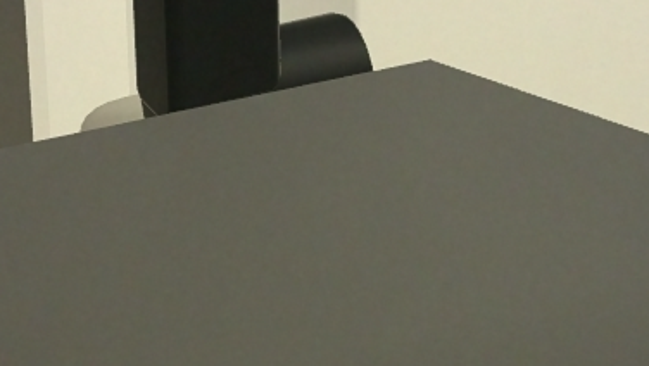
(1) How much farther off is pixel (311, 38) than pixel (349, 247)?
A) 0.258 meters
B) 1.131 meters
C) 0.540 meters
Solution: C
(2) Tell me how far into the scene pixel (472, 339) sits, measured from the camera.
A) 0.467 meters
B) 0.879 meters
C) 0.131 meters
D) 0.248 meters
Solution: A
(3) distance from camera to pixel (83, 315)?
A) 0.282 meters
B) 0.484 meters
Solution: B
(4) If I'm looking through this camera, how far away is pixel (446, 282)?
A) 0.295 meters
B) 0.482 meters
C) 0.787 meters
D) 1.287 meters
Solution: B
